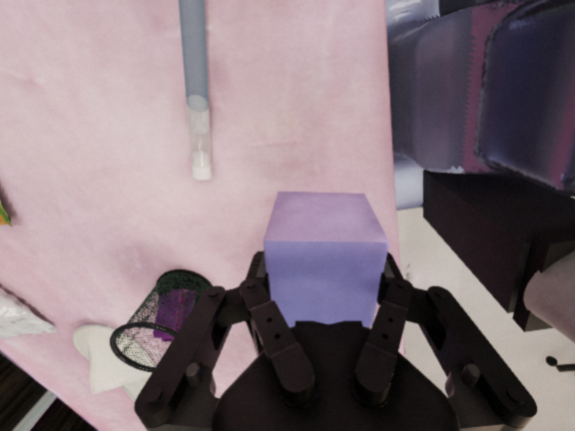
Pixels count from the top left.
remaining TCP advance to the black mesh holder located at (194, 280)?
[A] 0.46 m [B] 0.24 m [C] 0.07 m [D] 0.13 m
[D] 0.13 m
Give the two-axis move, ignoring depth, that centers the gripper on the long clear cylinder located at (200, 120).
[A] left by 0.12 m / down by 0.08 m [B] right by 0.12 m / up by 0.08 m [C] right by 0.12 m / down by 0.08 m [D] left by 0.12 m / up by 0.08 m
[D] left by 0.12 m / up by 0.08 m
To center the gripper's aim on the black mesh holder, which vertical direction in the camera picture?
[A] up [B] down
[B] down
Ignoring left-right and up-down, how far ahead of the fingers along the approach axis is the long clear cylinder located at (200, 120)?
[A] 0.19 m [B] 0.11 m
[B] 0.11 m
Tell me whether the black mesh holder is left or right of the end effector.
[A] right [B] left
[B] left
